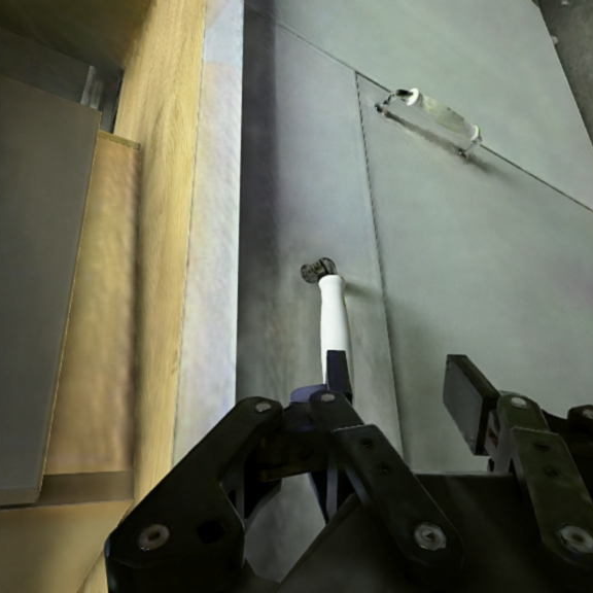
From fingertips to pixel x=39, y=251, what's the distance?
around 23.9 centimeters
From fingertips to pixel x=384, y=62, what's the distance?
around 40.9 centimeters
